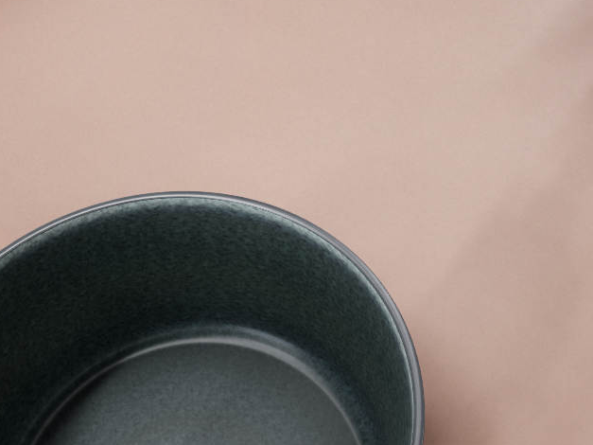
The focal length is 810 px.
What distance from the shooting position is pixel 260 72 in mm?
488

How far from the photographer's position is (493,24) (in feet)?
1.665

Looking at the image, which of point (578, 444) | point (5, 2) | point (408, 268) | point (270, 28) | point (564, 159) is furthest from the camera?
point (5, 2)

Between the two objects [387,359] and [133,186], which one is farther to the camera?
[133,186]

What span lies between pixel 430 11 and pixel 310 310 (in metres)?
0.267

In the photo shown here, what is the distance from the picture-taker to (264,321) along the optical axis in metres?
0.354

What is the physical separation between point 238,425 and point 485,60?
27.1 cm

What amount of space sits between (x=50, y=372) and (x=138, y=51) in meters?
0.238

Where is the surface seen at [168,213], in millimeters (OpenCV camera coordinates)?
(-49, -3, 312)

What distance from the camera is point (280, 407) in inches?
13.42

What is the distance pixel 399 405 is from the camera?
0.909ft

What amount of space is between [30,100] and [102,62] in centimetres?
5.1

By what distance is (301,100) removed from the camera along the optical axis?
47.0 cm

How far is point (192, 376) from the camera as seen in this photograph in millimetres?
352

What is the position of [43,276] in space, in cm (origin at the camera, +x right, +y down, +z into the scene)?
(-9.7, 2.1, 31.0)

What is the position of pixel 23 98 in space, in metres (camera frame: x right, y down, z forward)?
(-0.164, -0.074, 0.483)

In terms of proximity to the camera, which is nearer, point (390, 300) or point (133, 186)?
point (390, 300)

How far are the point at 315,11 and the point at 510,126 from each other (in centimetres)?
15.4

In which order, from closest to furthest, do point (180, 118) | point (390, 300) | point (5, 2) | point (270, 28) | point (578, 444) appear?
point (390, 300)
point (578, 444)
point (180, 118)
point (270, 28)
point (5, 2)

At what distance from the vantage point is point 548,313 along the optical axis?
36.9cm

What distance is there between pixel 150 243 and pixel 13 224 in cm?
13.0

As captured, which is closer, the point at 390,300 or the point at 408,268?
the point at 390,300

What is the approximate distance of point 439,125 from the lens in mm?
451
